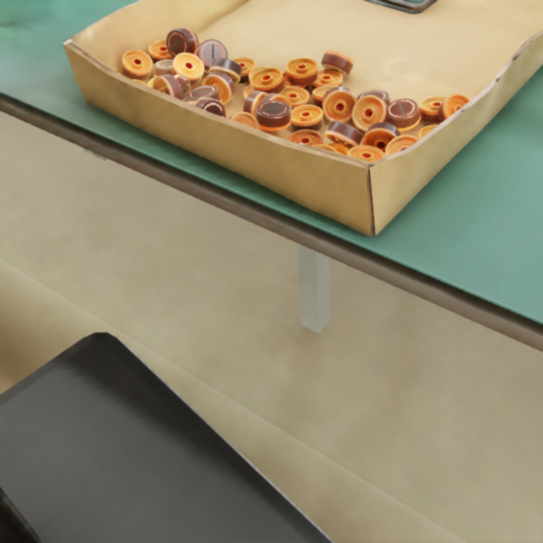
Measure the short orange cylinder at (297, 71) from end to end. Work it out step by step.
Physical span ≈ 2.6 cm
Edge pixels: (286, 71), (318, 71)
Span in the image = 318 - 286 = 32 px
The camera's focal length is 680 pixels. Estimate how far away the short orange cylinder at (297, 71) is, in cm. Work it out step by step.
Depth = focal length * physical span / span in the image = 680 * 2.6 / 32 = 55.2 cm
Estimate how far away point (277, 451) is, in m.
1.155
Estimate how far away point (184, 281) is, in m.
1.445
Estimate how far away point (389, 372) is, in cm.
124.9
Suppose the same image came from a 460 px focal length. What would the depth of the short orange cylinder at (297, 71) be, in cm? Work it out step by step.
Depth = focal length * physical span / span in the image = 460 * 2.6 / 32 = 37.4 cm
